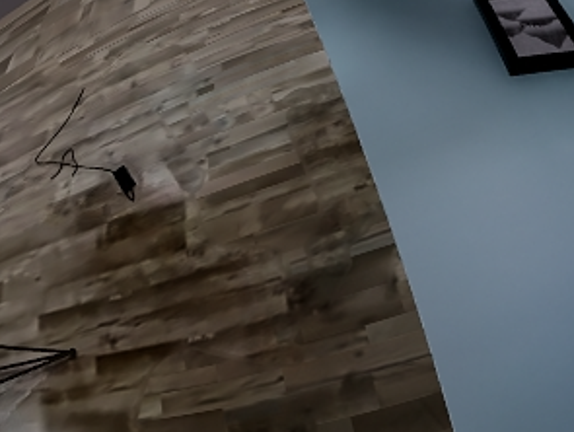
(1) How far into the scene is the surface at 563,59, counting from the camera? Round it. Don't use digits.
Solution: Forty-three centimetres.
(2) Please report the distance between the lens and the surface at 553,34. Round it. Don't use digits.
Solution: Forty-five centimetres.
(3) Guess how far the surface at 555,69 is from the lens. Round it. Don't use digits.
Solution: Forty-four centimetres.
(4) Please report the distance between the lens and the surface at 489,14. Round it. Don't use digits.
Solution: Forty-nine centimetres.
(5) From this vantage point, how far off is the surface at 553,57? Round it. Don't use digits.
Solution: Forty-three centimetres.
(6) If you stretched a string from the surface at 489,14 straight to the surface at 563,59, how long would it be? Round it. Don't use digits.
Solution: Twelve centimetres.
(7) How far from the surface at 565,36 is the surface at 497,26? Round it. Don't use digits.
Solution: Nine centimetres.
